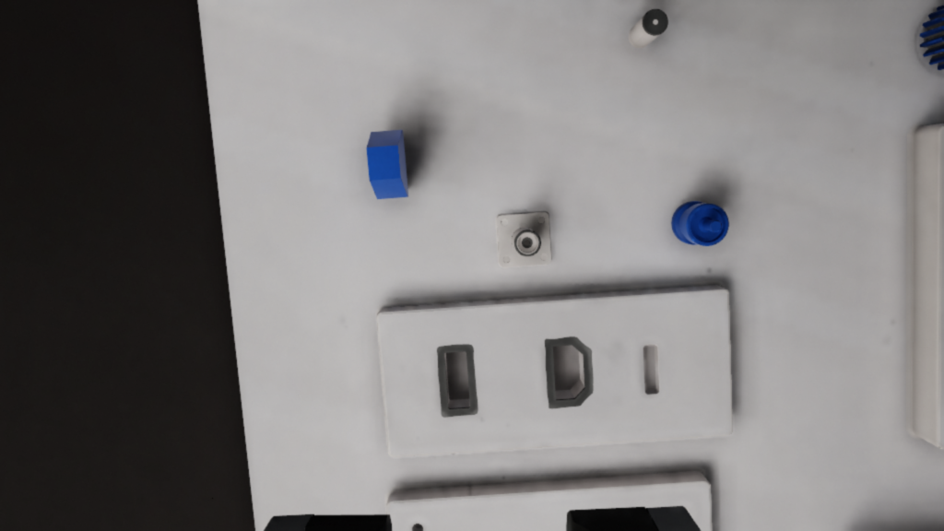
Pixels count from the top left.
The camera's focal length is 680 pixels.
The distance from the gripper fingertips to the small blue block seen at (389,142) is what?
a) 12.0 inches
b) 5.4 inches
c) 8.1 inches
b
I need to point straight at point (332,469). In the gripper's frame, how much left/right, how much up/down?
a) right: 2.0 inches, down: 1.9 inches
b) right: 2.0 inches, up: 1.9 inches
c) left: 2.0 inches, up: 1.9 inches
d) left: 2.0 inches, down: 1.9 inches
d
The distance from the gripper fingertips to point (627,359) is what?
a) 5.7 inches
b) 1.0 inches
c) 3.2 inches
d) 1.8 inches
a
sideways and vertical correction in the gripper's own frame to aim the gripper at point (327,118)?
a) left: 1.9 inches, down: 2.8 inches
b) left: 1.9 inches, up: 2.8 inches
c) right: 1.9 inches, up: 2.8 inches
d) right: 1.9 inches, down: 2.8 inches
b
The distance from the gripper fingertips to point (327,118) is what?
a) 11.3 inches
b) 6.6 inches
b
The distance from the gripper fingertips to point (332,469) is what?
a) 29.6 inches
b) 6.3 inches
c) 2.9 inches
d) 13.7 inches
b
